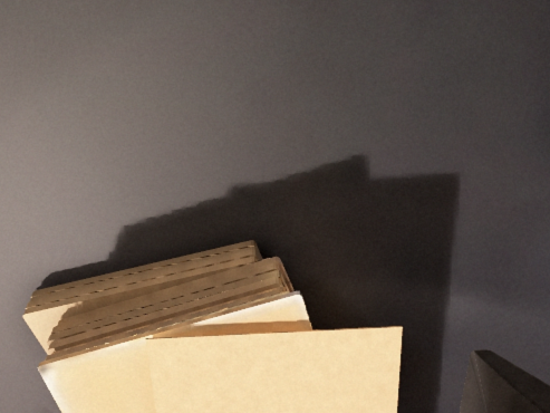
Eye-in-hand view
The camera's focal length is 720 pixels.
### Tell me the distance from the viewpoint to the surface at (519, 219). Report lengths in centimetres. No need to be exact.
21

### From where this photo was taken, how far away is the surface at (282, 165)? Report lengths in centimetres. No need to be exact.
20

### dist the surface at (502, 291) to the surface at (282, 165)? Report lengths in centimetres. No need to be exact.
8

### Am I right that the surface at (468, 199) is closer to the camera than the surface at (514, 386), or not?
no

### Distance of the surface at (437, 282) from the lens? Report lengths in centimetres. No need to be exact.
22

